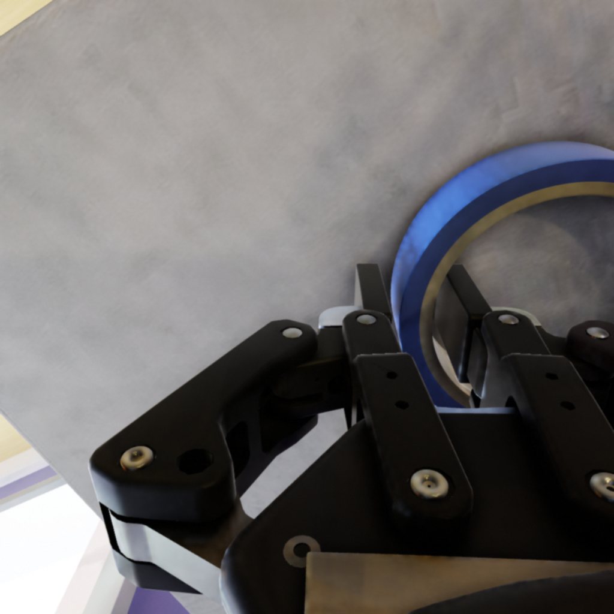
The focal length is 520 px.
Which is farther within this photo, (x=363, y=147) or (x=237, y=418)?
(x=363, y=147)

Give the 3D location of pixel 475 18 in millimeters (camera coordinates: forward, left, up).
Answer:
(142, -46, 79)

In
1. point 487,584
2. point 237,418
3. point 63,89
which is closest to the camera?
point 487,584

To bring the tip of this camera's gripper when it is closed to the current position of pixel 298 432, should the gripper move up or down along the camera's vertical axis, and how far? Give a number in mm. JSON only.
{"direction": "down", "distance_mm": 35}

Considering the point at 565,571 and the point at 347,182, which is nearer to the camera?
the point at 565,571

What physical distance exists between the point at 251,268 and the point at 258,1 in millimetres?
80

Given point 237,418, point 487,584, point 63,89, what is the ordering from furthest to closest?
point 63,89
point 237,418
point 487,584

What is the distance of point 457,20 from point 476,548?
134mm

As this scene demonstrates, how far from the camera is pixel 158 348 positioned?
19.4 centimetres

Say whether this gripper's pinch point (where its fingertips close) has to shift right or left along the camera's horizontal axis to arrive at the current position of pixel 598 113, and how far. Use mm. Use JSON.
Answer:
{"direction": "right", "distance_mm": 53}

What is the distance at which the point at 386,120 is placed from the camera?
6.09 inches

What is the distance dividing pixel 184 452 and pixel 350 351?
1.70 inches

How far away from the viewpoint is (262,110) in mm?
155

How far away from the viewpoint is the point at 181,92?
0.153 meters

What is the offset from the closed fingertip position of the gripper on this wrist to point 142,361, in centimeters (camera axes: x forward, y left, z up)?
(2.6, 9.5, -2.6)

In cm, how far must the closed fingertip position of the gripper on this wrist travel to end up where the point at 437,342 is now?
2.8

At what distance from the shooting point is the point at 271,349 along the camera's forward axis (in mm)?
114

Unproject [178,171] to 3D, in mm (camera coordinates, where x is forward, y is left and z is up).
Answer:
(164, 41, 43)

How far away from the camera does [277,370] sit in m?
0.111

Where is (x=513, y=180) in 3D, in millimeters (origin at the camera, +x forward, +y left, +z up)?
(137, -55, 34)

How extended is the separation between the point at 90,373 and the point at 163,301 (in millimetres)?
45

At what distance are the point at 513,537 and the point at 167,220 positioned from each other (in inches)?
5.44

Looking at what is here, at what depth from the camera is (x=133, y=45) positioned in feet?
0.485

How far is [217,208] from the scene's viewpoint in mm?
169

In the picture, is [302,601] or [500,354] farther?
[500,354]

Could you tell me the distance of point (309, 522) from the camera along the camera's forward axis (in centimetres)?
7.5
